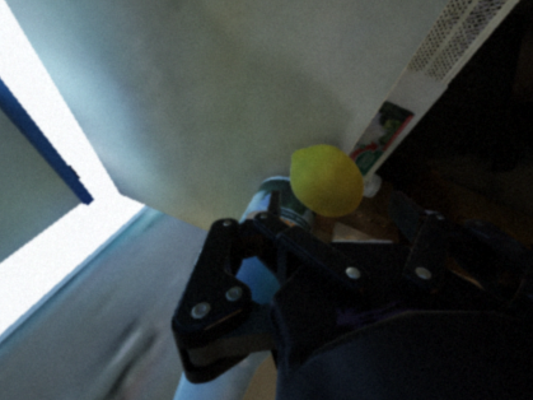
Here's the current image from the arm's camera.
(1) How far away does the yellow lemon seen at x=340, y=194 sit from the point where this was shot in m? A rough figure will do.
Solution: around 0.17 m
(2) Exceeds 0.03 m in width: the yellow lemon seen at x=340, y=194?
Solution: yes
